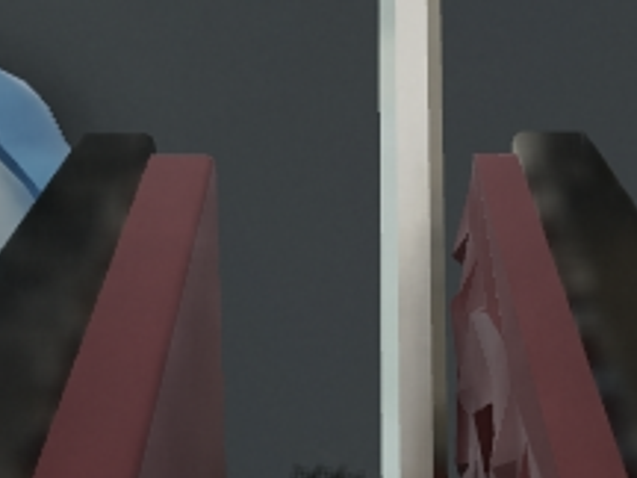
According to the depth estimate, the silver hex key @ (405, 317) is 0.084 metres from the camera.
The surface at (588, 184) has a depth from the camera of 0.069 metres.
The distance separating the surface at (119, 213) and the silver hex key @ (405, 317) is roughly 0.022 metres.
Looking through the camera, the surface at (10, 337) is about 0.054 metres away.
